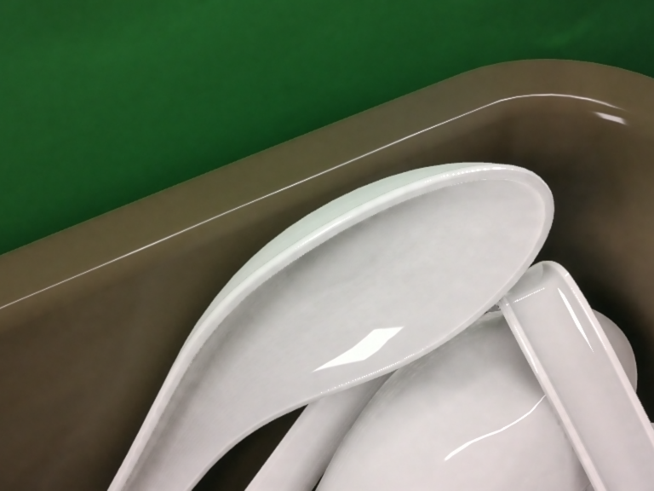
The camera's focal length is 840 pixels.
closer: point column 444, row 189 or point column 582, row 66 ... point column 444, row 189
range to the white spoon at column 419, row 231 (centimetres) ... 13.5
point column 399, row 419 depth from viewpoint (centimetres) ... 13.9
